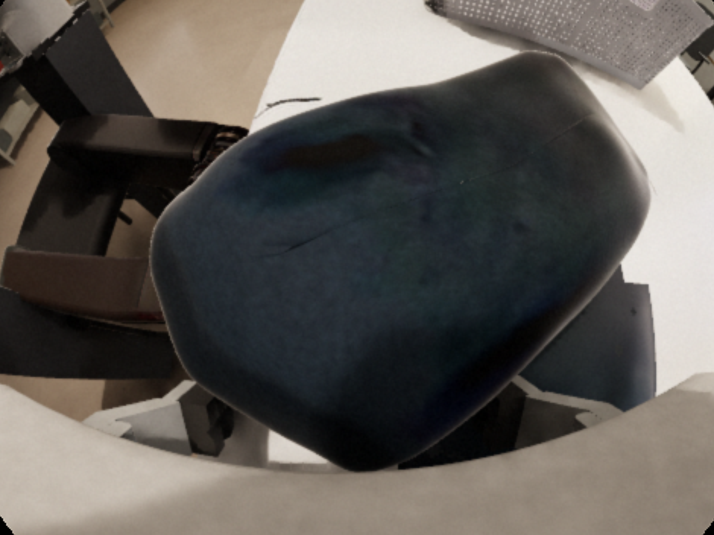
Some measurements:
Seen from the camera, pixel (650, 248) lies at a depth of 0.124 m.
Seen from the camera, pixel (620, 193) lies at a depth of 0.068 m.
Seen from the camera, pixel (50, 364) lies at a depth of 0.335 m.
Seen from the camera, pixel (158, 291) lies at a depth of 0.062 m.
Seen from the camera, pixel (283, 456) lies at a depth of 0.094 m.
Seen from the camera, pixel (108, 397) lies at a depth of 0.742 m.
